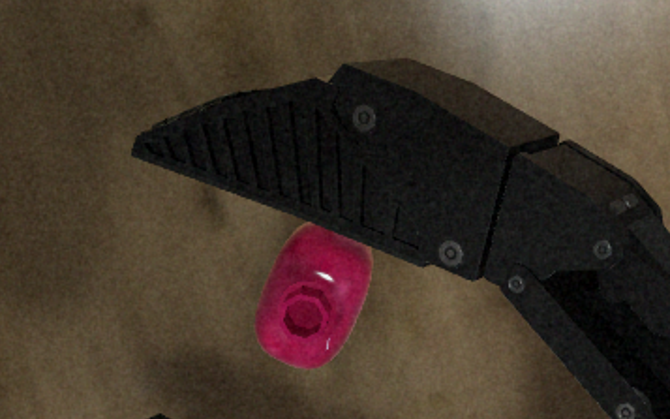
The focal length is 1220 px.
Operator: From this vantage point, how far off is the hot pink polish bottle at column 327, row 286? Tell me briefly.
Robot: It's roughly 0.333 m from the lens.
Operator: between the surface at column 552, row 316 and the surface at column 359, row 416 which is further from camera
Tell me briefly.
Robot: The surface at column 359, row 416 is further.
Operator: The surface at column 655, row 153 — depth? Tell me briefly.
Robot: Looks like 0.355 m.
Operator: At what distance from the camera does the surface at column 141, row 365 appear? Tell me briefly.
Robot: The surface at column 141, row 365 sits about 0.382 m away.
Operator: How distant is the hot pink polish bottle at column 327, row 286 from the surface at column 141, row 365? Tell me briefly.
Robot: It comes to 0.081 m.
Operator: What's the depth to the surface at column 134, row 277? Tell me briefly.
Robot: Around 0.377 m.
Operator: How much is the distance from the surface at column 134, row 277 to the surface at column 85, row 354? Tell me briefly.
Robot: I get 0.029 m.
